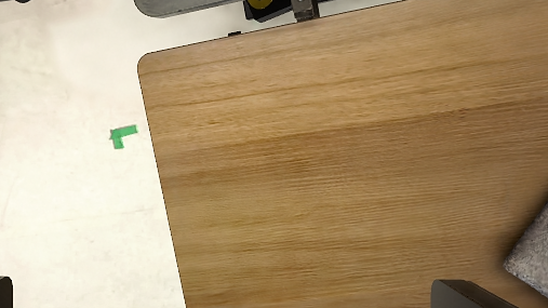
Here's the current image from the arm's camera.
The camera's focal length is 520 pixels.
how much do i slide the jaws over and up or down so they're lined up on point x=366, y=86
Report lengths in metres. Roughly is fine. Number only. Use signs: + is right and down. 0.13, -0.09
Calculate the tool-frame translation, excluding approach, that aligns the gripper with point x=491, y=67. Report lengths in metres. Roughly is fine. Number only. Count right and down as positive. 0.24, -0.11
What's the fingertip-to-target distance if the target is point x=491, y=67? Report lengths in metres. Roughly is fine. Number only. 0.44
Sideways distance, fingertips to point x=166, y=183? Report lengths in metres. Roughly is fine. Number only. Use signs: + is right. -0.06
